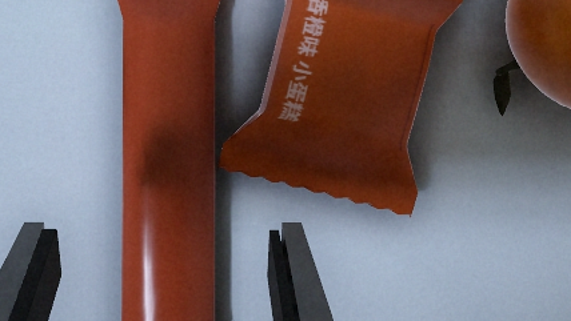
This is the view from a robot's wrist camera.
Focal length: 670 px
1. sideways offset the long red snack bar at 154,229 vs gripper
Give it in cm. Digits only. Positive means right.
-0.4
2. In the wrist view, how should the gripper be shifted to sit in line with the orange snack packet at 371,73 (cm)? Digits only. Positive means right and down.
(5.0, -2.6)
3. What two moves in the plane at right angles to the fingers would put the TCP in line with the point at 400,92 (cm)? Digits only. Count right and down as positive.
(5.8, -2.1)
